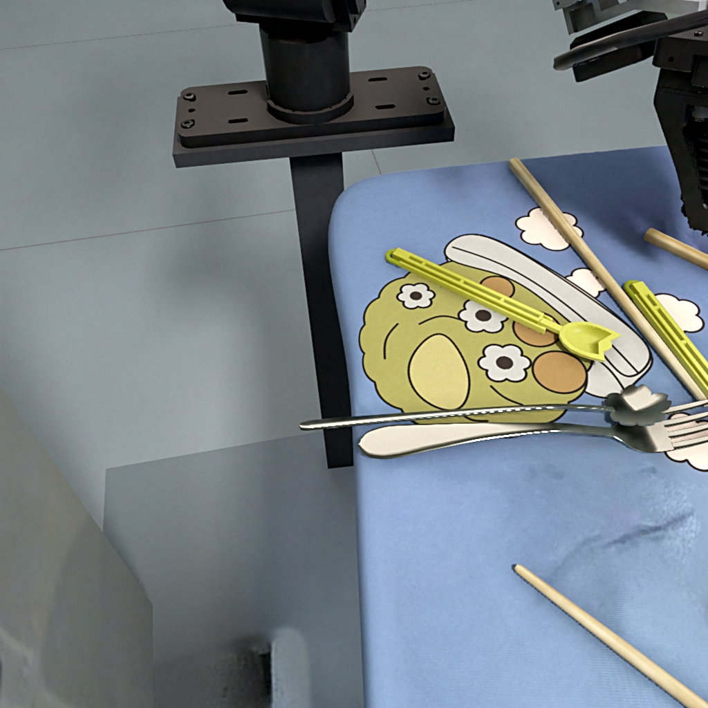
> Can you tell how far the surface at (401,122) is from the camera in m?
about 0.499 meters
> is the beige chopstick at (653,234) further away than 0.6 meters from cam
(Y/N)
N
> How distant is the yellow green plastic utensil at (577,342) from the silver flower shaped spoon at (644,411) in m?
about 0.052 meters
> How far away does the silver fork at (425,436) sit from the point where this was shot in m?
about 0.325 meters
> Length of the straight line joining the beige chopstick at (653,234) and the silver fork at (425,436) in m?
about 0.205 meters
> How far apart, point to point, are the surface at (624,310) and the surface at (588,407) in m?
about 0.078 meters
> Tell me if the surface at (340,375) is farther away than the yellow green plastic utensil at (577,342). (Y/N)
Y
